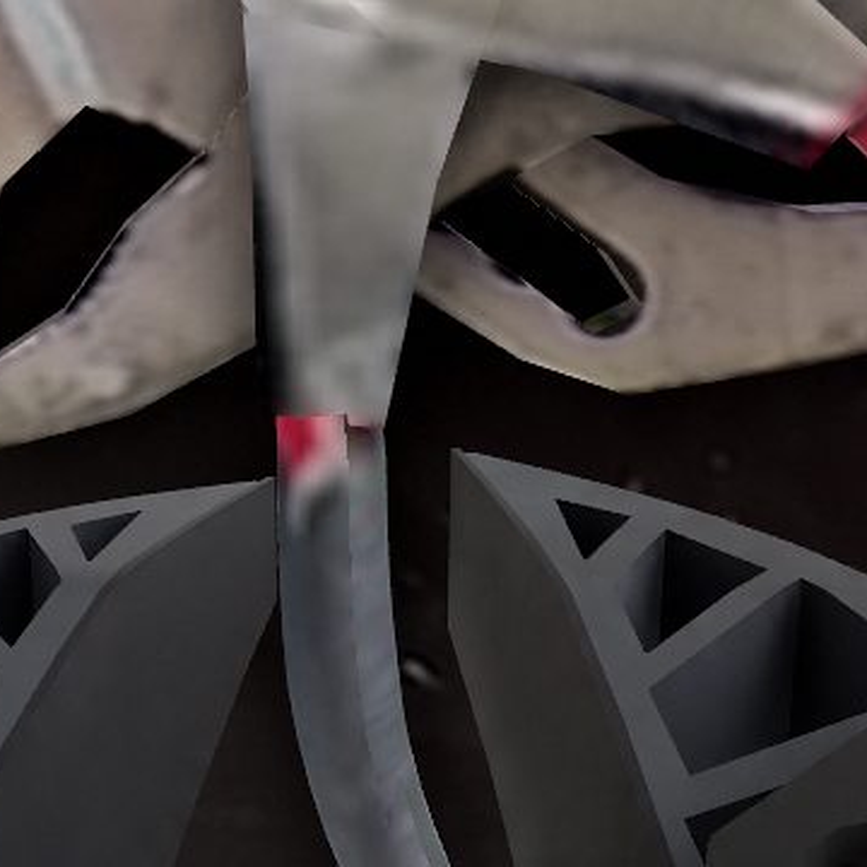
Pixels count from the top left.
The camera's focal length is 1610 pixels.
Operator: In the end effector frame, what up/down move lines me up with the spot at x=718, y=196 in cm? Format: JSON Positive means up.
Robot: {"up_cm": 2.2}
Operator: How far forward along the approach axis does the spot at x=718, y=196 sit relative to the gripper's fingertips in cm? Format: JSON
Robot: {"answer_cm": 3.2}
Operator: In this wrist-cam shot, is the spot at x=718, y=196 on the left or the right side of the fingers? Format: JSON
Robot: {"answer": "right"}
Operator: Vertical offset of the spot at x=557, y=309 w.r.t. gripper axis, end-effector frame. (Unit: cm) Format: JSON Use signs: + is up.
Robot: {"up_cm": 1.2}
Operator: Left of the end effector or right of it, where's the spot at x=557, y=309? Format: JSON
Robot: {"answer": "right"}
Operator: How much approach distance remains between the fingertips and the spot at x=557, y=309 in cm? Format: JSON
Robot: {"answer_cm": 3.0}
